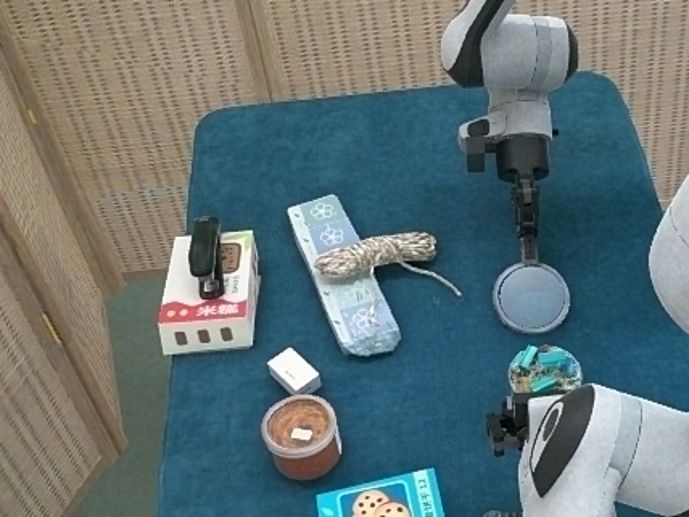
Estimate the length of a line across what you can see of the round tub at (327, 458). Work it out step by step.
True size ≈ 7.8 cm
Edges: (280, 471), (341, 447)
Apparent size = sqrt((341 - 280)^2 + (471 - 447)^2) = 66 px
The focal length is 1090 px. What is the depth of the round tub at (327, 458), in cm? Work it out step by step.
Depth = focal length * true size / apparent size = 1090 * 7.8 / 66 = 128.8 cm
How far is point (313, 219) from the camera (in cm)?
159.5
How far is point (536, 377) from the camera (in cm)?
134.9
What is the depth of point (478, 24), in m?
1.358
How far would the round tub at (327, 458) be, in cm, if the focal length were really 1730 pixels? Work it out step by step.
Depth = focal length * true size / apparent size = 1730 * 7.8 / 66 = 204.5 cm
